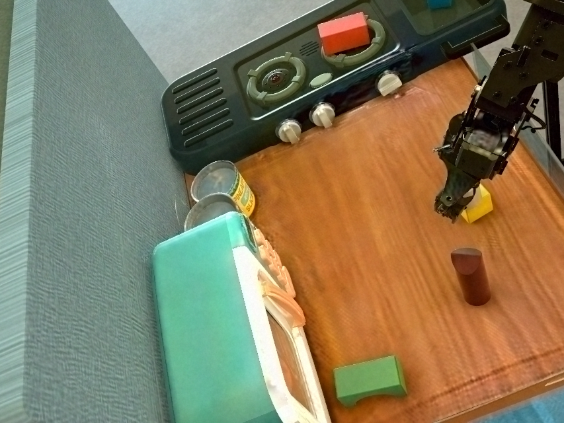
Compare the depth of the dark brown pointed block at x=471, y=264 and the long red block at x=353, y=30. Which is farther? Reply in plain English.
The more distant is the long red block.
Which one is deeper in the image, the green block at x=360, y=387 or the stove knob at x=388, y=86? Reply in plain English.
The stove knob is the farther one.
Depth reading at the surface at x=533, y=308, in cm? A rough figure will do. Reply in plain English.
It's about 61 cm away.
